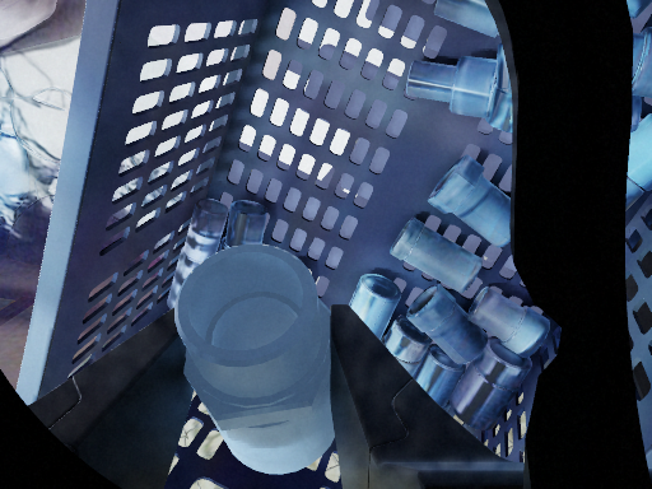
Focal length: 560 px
**Depth of the surface at (173, 335) from the viewer?**
10.4 cm.

**Measure the dark basket seen at (77, 255) to the blue pipe fitting seen at (261, 385), straight line.**
22.1 cm.

**I want to know how far the blue pipe fitting seen at (261, 385) is from the camera.**
10.0 cm.

**which of the dark basket seen at (77, 255) and the surface at (530, 386) does the camera see from farther away**
The surface at (530, 386).

**camera to the surface at (410, 147) distance pls**
38.8 cm.

**camera to the surface at (560, 410) distance pls**
1.7 cm.

**Need depth of the surface at (98, 414) from the camera.**
7.9 cm.

